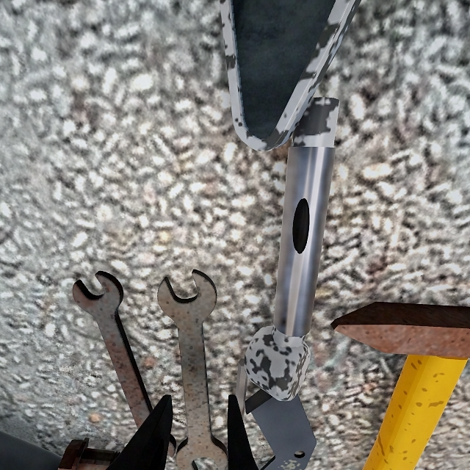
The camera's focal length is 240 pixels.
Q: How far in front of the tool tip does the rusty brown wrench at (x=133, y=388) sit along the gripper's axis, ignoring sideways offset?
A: 1.3 centimetres.
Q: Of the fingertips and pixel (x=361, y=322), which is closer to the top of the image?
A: Pixel (x=361, y=322).
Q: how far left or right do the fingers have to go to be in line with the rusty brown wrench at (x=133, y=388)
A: 3.7 centimetres to the left.
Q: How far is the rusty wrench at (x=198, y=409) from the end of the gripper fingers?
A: 2.5 centimetres.
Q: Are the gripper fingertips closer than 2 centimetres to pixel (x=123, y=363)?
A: No.
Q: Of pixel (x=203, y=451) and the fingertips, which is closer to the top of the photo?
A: The fingertips.
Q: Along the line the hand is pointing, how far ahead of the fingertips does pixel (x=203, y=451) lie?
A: 1.2 centimetres.
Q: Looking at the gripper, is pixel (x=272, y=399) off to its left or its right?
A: Right.
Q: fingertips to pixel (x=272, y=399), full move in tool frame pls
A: 3.5 centimetres to the right, 1.4 centimetres down, 1.2 centimetres forward.
